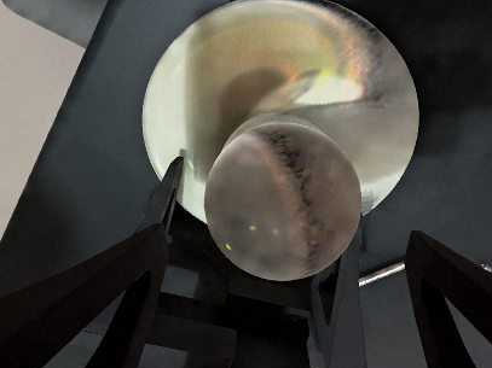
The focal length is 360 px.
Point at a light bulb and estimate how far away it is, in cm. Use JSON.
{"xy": [273, 225], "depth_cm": 10.7}
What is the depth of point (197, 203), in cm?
19.6
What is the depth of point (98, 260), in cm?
8.2
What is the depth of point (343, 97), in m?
0.158
